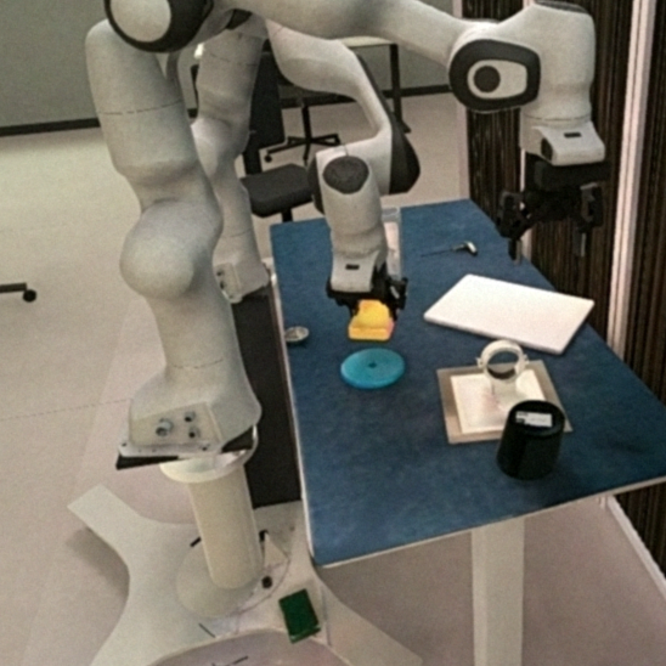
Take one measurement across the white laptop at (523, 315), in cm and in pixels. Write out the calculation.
True size ≈ 29.7 cm
Opposite edges: (441, 297), (578, 328)
Size in the image = √((578 - 441)² + (328 - 297)²) = 140 px
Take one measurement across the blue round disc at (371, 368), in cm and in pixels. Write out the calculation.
True size ≈ 11.5 cm
Opposite edges: (341, 368), (404, 368)
Size in the image = 404 - 341 = 63 px
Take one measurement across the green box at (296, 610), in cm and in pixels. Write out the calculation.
True size ≈ 10.4 cm
Opposite edges: (291, 593), (306, 637)
Size in the image = √((306 - 291)² + (637 - 593)²) = 46 px
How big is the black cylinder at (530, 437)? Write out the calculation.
True size ≈ 11.7 cm
Opposite edges: (520, 479), (540, 399)
Size in the image = √((540 - 520)² + (479 - 399)²) = 82 px
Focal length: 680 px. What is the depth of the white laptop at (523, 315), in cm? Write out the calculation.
Depth = focal length · true size / size in the image = 680 · 29.7 / 140 = 144.3 cm
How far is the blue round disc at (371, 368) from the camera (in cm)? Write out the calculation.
Depth = focal length · true size / size in the image = 680 · 11.5 / 63 = 124.1 cm
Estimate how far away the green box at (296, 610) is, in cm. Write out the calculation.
Depth = focal length · true size / size in the image = 680 · 10.4 / 46 = 153.7 cm
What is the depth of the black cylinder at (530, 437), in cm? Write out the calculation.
Depth = focal length · true size / size in the image = 680 · 11.7 / 82 = 97.0 cm
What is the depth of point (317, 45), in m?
1.108
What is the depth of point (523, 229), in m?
0.910
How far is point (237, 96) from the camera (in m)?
1.344
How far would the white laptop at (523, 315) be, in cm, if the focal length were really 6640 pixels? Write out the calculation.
Depth = focal length · true size / size in the image = 6640 · 29.7 / 140 = 1408.6 cm
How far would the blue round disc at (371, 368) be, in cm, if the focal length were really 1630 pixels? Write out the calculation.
Depth = focal length · true size / size in the image = 1630 · 11.5 / 63 = 297.5 cm
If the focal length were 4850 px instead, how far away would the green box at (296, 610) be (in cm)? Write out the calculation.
Depth = focal length · true size / size in the image = 4850 · 10.4 / 46 = 1096.5 cm
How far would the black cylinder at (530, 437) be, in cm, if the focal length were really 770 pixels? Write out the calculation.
Depth = focal length · true size / size in the image = 770 · 11.7 / 82 = 109.9 cm
